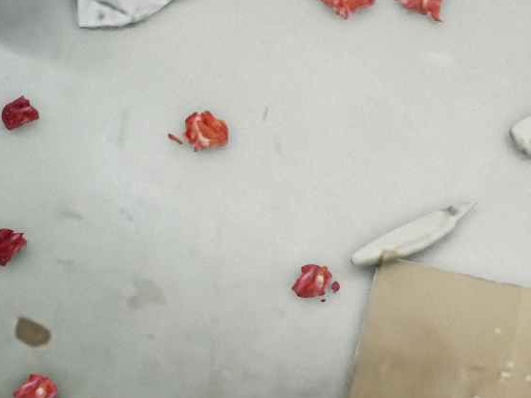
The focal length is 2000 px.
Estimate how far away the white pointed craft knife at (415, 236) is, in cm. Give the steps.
Actual size ≈ 1.7 cm
Edge pixels: (409, 222), (422, 250)
Apparent size = √((422 - 409)² + (250 - 222)²) = 31 px
Depth = focal length · actual size / apparent size = 2000 · 1.7 / 31 = 109.7 cm
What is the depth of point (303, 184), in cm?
113.5
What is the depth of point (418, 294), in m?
1.104
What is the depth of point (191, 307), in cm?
110.0
